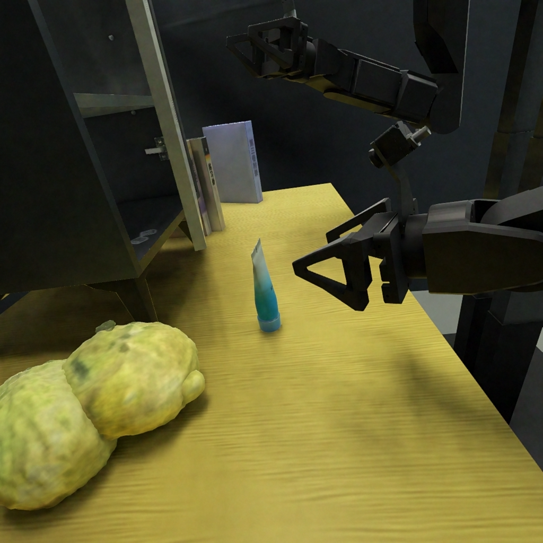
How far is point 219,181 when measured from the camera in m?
1.098

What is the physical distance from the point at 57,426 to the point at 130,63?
0.658m

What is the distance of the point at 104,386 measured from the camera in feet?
0.988

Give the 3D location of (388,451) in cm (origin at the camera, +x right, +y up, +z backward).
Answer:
(10.8, -16.6, -29.1)

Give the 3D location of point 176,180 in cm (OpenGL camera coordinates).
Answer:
(-11.5, 11.0, -38.1)

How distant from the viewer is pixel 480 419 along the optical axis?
1.001ft

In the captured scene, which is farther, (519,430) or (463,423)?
(519,430)

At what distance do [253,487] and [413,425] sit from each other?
0.533 ft

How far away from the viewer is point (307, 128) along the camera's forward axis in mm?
1355

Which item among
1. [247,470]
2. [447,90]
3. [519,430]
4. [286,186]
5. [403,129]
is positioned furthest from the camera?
[286,186]

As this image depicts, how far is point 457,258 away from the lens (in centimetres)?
23.4

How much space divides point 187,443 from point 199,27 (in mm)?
1456

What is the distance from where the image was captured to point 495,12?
1182 mm

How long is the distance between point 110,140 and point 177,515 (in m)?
0.708

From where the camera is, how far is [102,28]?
23.61 inches

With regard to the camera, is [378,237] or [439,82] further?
[439,82]

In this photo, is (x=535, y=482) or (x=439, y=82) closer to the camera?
(x=535, y=482)

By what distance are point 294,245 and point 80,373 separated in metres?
0.500

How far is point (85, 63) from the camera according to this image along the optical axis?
627mm

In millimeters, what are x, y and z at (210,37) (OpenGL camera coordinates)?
(-239, 918, -1240)

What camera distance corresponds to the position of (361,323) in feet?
1.485

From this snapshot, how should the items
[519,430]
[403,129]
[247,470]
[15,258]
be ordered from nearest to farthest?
[403,129], [247,470], [15,258], [519,430]

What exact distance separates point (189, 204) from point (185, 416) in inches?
9.87
